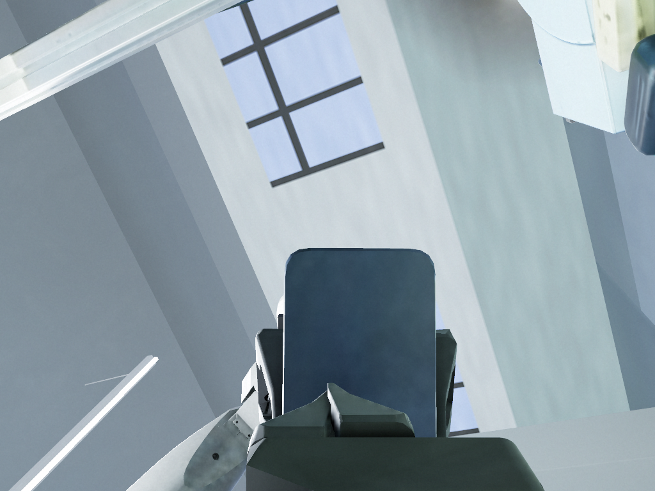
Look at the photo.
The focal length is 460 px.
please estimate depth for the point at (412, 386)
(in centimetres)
Roughly 22.5 centimetres from the viewpoint.

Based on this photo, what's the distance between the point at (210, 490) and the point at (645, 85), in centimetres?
About 70.5 centimetres apart.

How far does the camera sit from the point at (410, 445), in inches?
Somewhere near 4.7 inches.

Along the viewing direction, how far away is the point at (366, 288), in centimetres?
The camera is 22.8 centimetres from the point at (366, 288).

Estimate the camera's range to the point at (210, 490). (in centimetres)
66.3 centimetres, roughly.

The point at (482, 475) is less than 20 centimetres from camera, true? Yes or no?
yes

